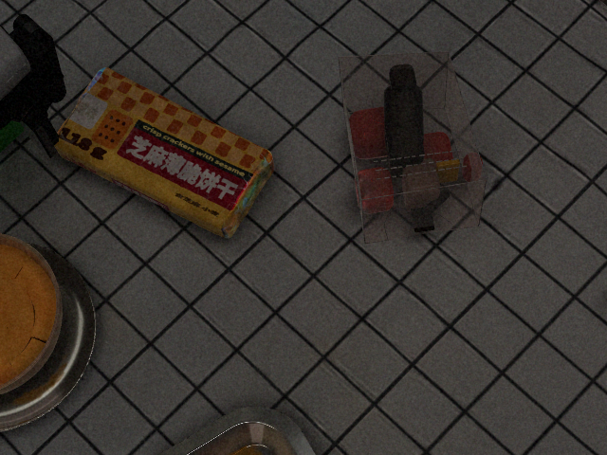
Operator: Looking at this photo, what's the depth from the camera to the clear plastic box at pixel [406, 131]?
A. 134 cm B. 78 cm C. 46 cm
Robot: B
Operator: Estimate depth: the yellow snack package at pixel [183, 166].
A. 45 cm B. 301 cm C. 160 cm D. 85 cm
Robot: D
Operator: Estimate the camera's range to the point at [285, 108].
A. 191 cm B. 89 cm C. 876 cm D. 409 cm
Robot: B
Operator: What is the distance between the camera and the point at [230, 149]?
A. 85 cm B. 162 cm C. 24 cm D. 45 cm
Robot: A
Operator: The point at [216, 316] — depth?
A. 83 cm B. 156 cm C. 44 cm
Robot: A
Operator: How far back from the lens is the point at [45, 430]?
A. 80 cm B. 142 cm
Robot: A
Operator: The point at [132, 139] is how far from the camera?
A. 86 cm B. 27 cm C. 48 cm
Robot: A
